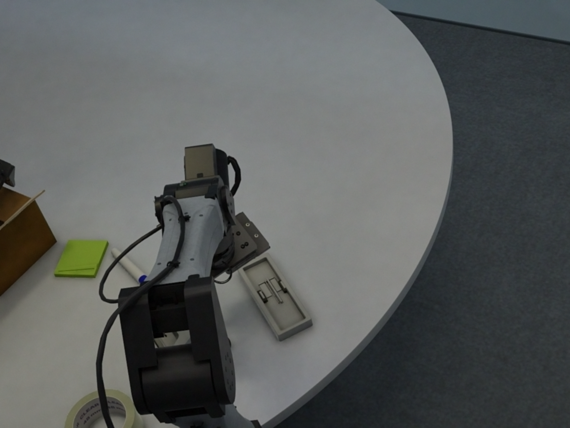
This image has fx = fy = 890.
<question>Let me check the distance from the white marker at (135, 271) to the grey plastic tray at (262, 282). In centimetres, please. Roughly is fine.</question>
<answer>~22 centimeters</answer>
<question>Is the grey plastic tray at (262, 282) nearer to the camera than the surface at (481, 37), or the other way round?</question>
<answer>The grey plastic tray at (262, 282)</answer>
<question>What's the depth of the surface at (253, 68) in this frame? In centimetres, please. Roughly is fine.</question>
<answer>~183 centimeters</answer>
